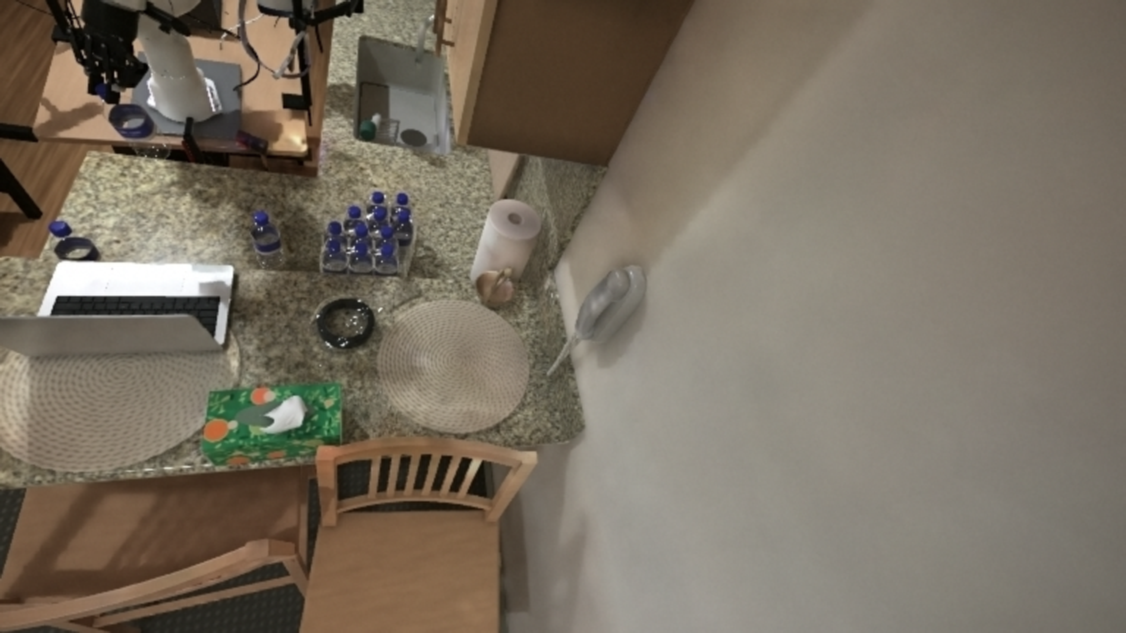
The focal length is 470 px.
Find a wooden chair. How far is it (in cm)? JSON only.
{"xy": [402, 586], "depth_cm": 115.9}
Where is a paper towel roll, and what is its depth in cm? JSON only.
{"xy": [506, 229], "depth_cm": 127.1}
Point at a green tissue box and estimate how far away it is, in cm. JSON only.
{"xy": [235, 431], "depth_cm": 86.8}
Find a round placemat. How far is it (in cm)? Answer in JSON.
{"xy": [472, 369], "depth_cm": 120.2}
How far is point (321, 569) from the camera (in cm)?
112.4
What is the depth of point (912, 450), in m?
0.448
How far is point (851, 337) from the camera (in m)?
0.508
